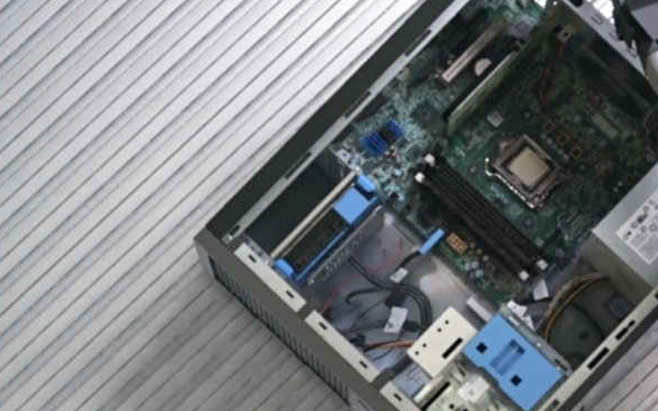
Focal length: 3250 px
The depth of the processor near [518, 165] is 3.17 m.
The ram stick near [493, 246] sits 3.13 m from the camera.
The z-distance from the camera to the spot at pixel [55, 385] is 3.17 m.
